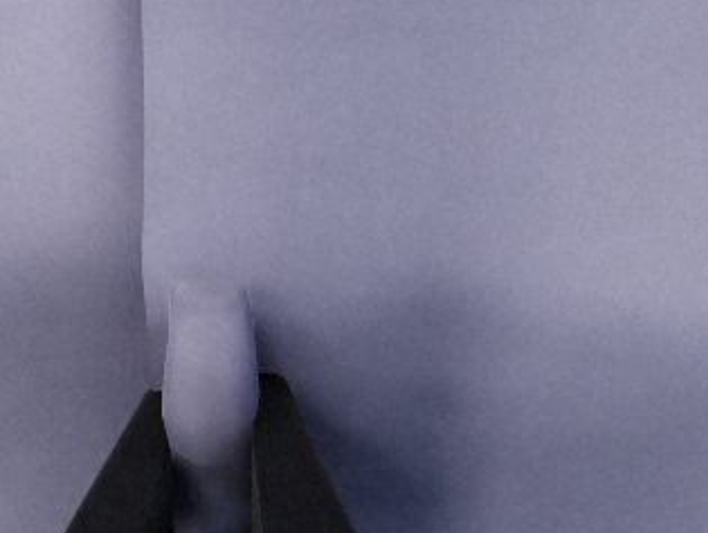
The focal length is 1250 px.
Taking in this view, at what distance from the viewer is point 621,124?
0.372 ft

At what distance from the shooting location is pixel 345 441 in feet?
0.46

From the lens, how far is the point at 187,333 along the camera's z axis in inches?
4.72

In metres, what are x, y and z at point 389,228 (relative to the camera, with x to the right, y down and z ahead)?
(0.003, -0.004, 0.120)

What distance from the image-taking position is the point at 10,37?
12.1 centimetres

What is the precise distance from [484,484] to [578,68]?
0.06m

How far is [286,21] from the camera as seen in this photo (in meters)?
0.11

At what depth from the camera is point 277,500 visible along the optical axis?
10.7 centimetres

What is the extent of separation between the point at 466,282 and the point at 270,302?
1.9 cm

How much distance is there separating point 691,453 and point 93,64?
7.8cm

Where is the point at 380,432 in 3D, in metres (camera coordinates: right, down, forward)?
(0.003, 0.018, 0.139)

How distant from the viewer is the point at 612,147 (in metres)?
0.12

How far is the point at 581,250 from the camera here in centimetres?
12.3

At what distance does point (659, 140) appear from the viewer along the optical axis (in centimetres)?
11.5

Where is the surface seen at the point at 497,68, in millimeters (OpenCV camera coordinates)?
(12, -17, 109)
